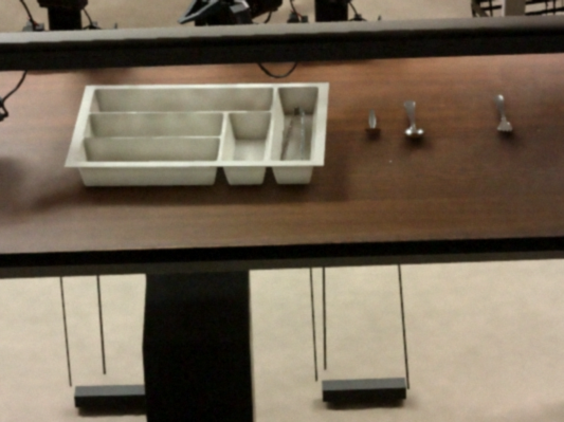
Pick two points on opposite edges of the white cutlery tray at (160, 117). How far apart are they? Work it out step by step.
True size ≈ 43.3 cm
Opposite edges: (73, 136), (325, 133)
Apparent size = sqrt((325 - 73)^2 + (136 - 133)^2) = 252 px
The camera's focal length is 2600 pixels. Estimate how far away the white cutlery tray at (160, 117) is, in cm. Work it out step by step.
Distance from the camera = focal length * true size / apparent size = 2600 * 43.3 / 252 = 446.7 cm
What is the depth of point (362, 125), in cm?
457.7
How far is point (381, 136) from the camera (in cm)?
453.1
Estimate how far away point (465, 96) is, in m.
4.67
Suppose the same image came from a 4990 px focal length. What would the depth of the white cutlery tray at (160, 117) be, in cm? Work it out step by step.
Distance from the camera = focal length * true size / apparent size = 4990 * 43.3 / 252 = 857.4 cm
